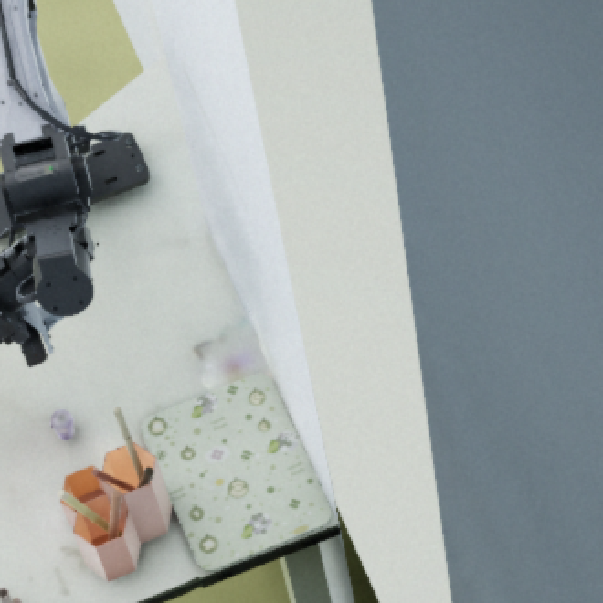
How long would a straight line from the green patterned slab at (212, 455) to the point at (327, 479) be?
around 0.17 m
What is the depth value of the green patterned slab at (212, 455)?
around 3.09 m
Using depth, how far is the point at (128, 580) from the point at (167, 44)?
around 0.57 m
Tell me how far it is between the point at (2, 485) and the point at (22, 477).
around 0.02 m
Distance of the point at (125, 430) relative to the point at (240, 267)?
around 0.22 m
